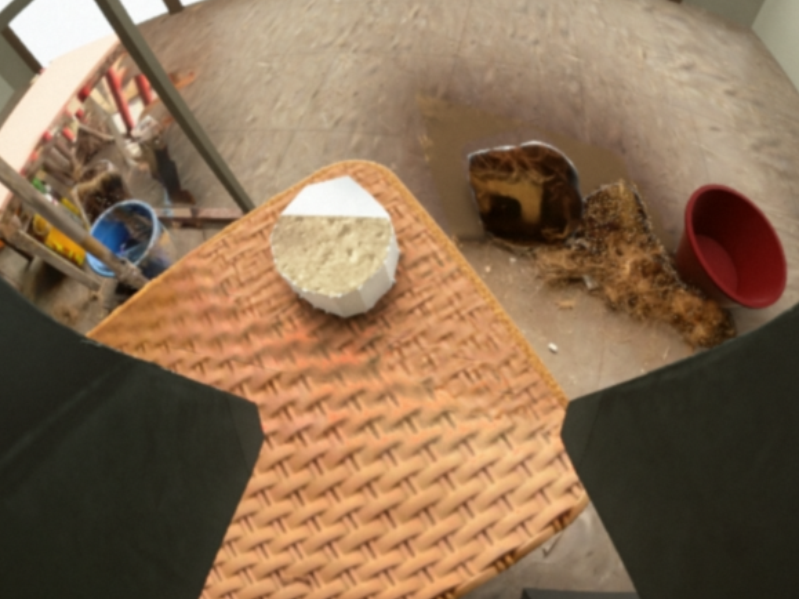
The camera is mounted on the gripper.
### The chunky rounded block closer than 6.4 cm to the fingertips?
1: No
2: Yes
1: No

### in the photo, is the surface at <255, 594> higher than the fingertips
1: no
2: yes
1: no

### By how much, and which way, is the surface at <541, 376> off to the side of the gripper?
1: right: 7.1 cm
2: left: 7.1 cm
1: right: 7.1 cm

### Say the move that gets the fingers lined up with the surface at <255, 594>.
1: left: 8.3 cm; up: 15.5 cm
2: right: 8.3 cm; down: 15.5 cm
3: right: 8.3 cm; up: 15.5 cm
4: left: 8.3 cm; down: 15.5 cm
4: left: 8.3 cm; down: 15.5 cm

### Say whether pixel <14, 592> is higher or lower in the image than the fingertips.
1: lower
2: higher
1: lower

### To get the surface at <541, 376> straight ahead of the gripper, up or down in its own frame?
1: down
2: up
1: down

